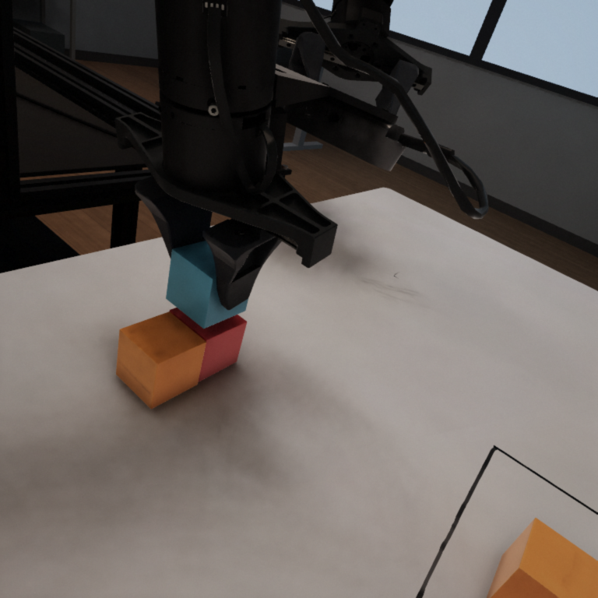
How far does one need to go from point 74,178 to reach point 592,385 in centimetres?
62.3

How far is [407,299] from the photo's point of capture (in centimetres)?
53.7

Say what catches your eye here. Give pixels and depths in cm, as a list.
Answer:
- orange block (163, 354): 30.1 cm

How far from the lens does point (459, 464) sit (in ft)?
1.137

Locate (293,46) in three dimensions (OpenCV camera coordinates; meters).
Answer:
(-0.006, -0.246, 0.467)

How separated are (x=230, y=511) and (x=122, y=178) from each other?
48.2 cm

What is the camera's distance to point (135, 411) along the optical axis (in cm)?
31.0

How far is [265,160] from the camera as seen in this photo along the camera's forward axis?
267 mm

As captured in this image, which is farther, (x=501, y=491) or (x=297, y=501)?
(x=501, y=491)

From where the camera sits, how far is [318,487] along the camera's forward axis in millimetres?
298

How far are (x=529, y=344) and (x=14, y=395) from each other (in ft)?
1.591

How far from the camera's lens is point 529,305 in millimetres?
610

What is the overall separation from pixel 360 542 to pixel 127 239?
2.306ft

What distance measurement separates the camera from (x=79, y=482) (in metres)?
0.261

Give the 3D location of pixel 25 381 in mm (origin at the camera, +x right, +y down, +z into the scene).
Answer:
(-175, 52, 307)

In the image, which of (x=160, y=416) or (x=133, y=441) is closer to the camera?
(x=133, y=441)

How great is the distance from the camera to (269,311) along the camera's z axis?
17.54 inches

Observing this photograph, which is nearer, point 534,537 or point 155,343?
point 534,537
